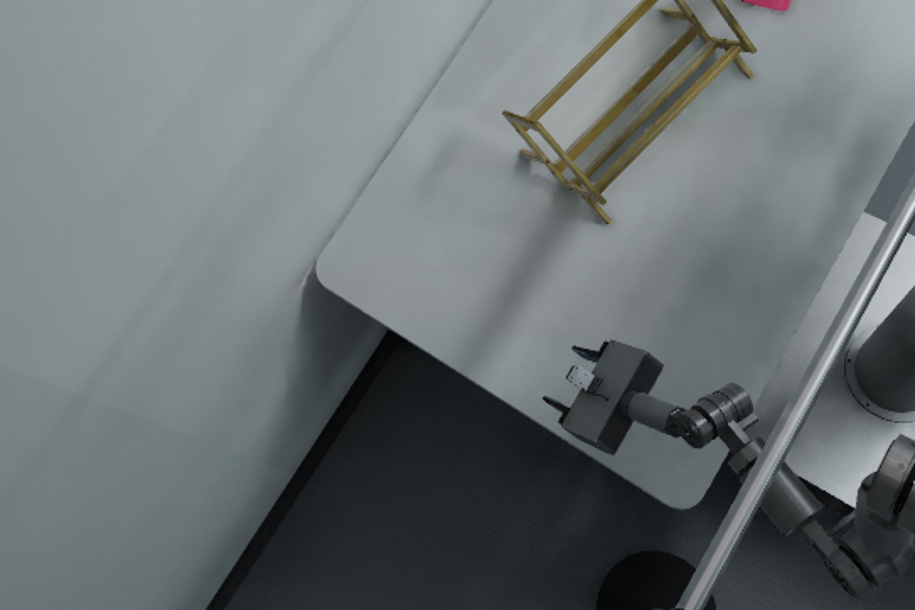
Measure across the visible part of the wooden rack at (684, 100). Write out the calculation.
True size ~ 42.7 cm
Edge pixels: (551, 173), (722, 1)
Size in pixels = sqrt((722 - 551)**2 + (173 - 1)**2) = 243 px
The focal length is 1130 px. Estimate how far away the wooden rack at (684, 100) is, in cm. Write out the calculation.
Depth = focal length * true size / size in pixels = 1130 * 42.7 / 243 = 198.6 cm
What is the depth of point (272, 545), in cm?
267.8
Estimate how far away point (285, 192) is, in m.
1.891
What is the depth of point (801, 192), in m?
2.014
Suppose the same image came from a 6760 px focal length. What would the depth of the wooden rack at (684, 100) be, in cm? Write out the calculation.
Depth = focal length * true size / size in pixels = 6760 * 42.7 / 243 = 1187.9 cm
